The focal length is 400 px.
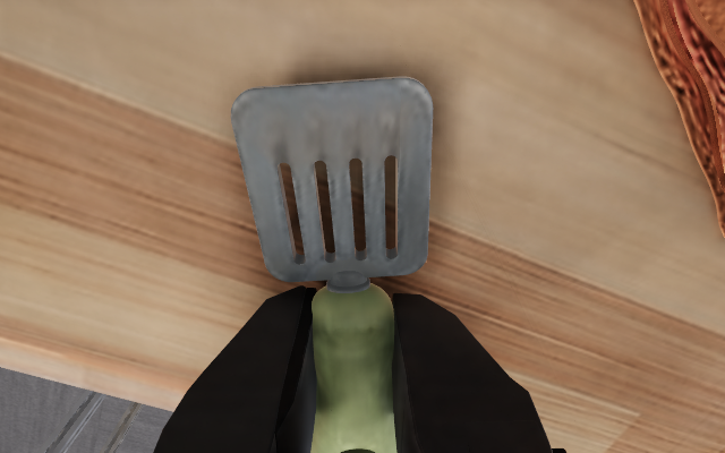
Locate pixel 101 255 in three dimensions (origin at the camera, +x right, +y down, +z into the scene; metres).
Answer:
(-0.060, 0.007, 0.090)

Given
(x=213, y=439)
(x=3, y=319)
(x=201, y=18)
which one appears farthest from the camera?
(x=3, y=319)

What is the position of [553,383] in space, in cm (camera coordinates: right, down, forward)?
(5.2, 4.3, 10.9)

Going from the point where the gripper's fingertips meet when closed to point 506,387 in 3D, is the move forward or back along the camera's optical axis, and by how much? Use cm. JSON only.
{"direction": "back", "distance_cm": 3.4}

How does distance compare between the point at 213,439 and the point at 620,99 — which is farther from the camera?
the point at 620,99

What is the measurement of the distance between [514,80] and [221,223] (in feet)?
0.22

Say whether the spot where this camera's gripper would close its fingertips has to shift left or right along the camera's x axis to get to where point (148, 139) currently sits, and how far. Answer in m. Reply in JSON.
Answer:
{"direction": "left", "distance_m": 0.042}

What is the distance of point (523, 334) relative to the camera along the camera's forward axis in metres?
0.10

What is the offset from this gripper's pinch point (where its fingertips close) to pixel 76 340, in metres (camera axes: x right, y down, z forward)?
(-0.071, 0.003, 0.008)

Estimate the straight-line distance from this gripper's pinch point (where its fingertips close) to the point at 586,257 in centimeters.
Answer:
5.7

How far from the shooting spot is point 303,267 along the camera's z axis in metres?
0.08

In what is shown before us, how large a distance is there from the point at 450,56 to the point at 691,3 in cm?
3.9

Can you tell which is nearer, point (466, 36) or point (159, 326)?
point (466, 36)

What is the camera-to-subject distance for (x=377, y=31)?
0.07 m

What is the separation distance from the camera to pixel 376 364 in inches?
3.10

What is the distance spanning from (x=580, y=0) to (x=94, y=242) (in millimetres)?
110

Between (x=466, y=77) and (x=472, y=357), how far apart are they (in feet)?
0.17

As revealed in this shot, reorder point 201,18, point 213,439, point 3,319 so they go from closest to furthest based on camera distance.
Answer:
point 213,439
point 201,18
point 3,319

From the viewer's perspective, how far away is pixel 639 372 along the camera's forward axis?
4.24 inches

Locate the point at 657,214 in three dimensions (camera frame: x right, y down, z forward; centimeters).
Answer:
(6.6, -0.3, 8.8)

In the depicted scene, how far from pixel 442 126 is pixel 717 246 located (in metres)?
0.07

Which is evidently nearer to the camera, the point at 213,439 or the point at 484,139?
the point at 213,439

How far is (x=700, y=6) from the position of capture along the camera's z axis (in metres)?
0.06

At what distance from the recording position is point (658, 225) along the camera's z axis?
9.0 centimetres

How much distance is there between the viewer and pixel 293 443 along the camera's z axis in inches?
2.35

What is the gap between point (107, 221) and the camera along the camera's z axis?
0.286 ft

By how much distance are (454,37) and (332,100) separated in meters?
0.03
